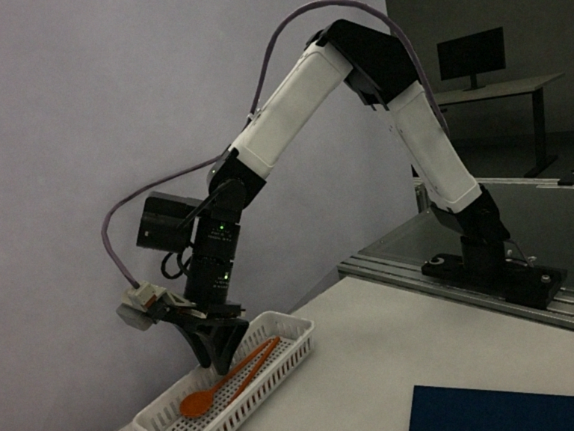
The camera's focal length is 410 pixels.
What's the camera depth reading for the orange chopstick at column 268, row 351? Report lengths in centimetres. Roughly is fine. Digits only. 62
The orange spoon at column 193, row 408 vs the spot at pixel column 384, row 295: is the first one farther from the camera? no
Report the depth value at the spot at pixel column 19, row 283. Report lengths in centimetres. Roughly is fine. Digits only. 52
